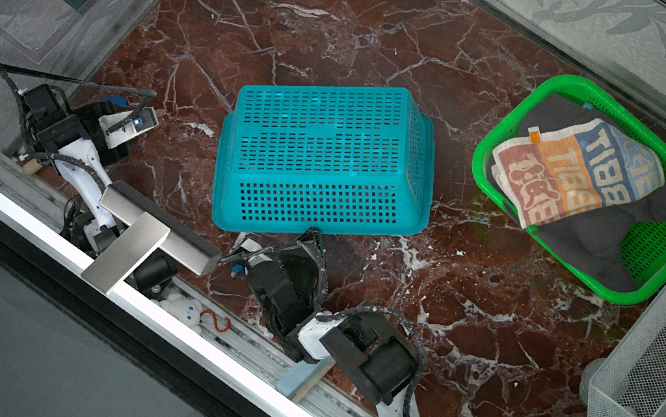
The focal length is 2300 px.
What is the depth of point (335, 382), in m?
3.714
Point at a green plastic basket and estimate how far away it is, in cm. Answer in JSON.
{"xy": [562, 85], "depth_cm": 380.4}
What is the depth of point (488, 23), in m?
3.954
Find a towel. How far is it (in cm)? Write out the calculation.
Location: (586, 169)
Endpoints: (498, 185), (648, 147)
Apparent span = √((648 - 498)² + (185 - 147)²) = 155 px
Actual span ≈ 25.4 cm
Distance from the camera = focal length × actual span / apparent span = 2300 × 25.4 / 155 = 376.9 cm
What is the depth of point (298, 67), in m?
3.928
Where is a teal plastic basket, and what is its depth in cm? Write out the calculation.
Location: (413, 217)
Endpoints: (216, 158), (434, 162)
Apparent span = √((434 - 216)² + (162 - 158)²) = 218 px
Actual span ≈ 36.1 cm
Distance from the camera = focal length × actual span / apparent span = 2300 × 36.1 / 218 = 380.9 cm
